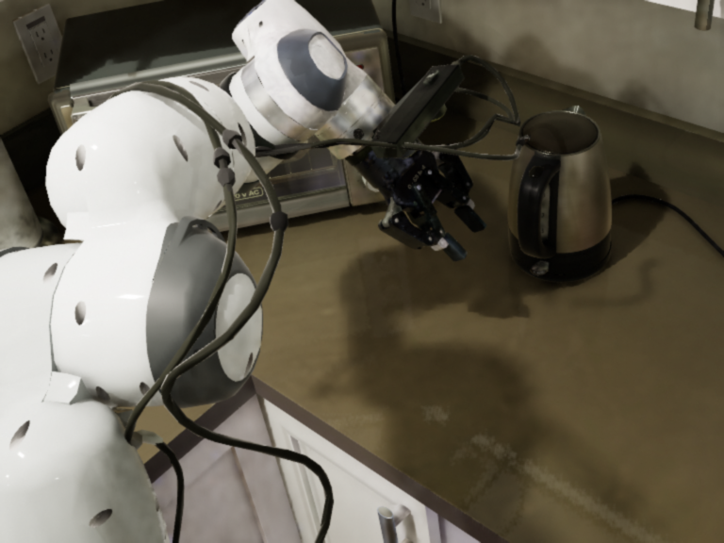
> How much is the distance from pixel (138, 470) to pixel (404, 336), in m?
0.668 metres.
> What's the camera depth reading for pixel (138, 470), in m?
0.575 metres.
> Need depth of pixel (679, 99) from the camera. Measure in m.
1.294 metres.
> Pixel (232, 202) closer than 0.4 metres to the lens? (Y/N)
N.
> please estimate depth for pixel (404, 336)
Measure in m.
1.213 metres.
